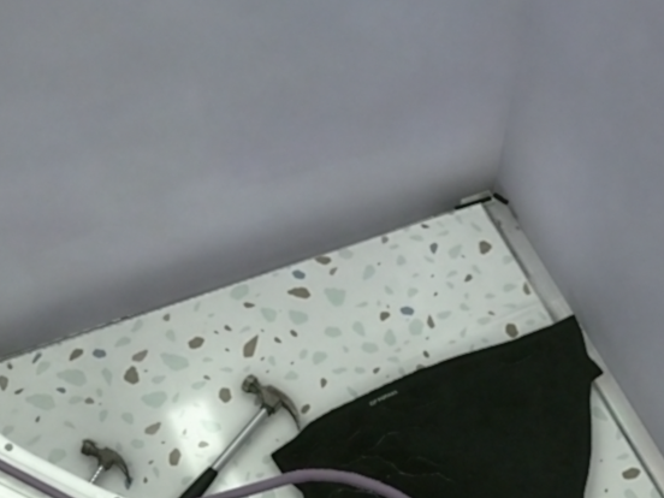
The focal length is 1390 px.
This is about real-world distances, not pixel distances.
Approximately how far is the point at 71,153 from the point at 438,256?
0.47 metres

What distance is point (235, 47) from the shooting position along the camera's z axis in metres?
1.35

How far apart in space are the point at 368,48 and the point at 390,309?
0.31 meters

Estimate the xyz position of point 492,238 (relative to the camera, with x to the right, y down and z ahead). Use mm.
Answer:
(186, -11, 1637)

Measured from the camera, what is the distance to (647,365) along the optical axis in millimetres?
1459

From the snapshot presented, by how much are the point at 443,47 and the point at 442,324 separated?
0.31m

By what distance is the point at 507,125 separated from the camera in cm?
161.6

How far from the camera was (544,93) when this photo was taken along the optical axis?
149.7 centimetres

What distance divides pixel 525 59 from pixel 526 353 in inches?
12.38

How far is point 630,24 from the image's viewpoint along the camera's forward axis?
1284 mm

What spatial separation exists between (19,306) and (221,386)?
243 mm

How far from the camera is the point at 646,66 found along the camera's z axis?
128.0 centimetres

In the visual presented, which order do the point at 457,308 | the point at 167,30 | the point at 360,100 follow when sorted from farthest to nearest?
the point at 457,308 → the point at 360,100 → the point at 167,30

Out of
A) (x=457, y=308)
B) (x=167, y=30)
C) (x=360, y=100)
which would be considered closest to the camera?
(x=167, y=30)

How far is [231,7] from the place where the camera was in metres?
1.30

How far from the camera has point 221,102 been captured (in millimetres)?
1400

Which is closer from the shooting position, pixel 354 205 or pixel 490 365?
pixel 490 365

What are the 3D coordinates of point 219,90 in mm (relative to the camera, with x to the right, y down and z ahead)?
(-112, -157, 1385)

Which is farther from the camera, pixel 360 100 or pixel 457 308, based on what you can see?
pixel 457 308

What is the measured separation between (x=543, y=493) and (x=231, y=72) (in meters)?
0.52

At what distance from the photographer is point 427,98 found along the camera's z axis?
1.52 meters

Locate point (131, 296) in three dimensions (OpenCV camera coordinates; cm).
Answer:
(-23.0, 5.4, 159.2)
